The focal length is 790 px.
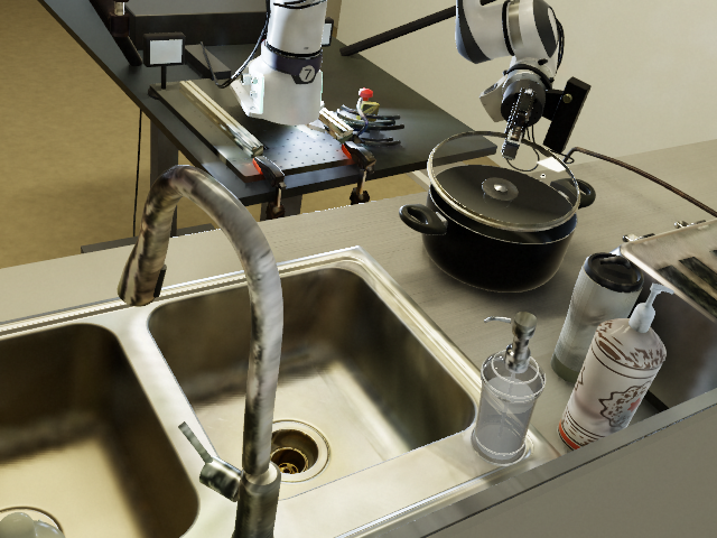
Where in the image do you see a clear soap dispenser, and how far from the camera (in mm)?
[494,445], 948 mm

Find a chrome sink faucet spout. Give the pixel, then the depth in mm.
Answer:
(151, 270), 765 mm

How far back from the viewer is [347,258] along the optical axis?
4.159ft

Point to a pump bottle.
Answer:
(603, 408)

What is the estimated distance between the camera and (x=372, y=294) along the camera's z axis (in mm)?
1218

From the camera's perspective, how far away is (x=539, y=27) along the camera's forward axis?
4.645 feet

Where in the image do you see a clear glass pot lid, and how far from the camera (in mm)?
(524, 192), 1276 mm

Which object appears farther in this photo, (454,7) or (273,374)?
(454,7)

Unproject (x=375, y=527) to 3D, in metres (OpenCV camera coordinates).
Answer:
(0.019, 0.280, 0.854)

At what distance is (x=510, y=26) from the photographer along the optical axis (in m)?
1.43

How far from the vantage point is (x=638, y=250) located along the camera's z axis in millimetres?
1089

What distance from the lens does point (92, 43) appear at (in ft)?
6.52

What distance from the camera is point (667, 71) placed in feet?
9.54

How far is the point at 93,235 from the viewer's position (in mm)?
2810

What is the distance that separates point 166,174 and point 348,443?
626 millimetres

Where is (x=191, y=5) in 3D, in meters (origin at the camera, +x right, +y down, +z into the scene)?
(-0.438, -0.690, 2.059)

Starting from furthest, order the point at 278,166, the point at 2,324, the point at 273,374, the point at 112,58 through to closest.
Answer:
the point at 112,58 > the point at 278,166 > the point at 2,324 > the point at 273,374

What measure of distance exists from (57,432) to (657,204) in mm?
1196

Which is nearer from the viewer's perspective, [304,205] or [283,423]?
[283,423]

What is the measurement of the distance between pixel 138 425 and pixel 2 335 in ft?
0.68

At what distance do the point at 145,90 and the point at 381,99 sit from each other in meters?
0.58
